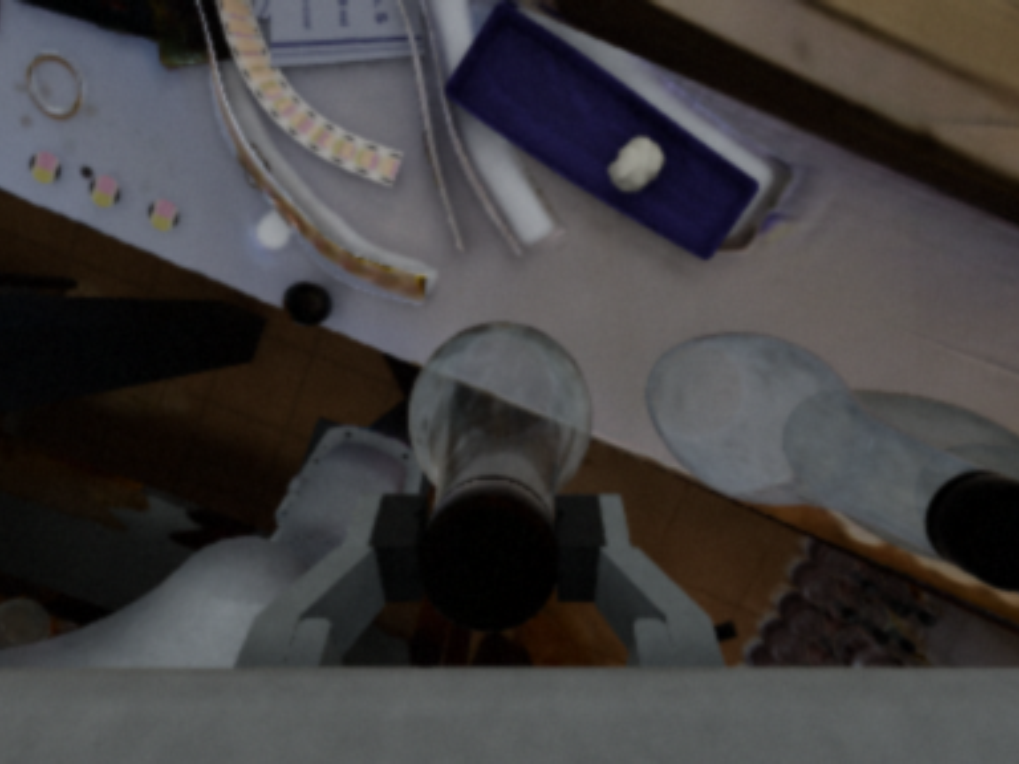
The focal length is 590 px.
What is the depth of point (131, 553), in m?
1.21
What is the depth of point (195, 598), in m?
0.41
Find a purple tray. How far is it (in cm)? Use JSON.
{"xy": [574, 107], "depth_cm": 42.2}
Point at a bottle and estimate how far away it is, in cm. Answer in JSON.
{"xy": [468, 431], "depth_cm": 18.0}
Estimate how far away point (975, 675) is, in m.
0.09
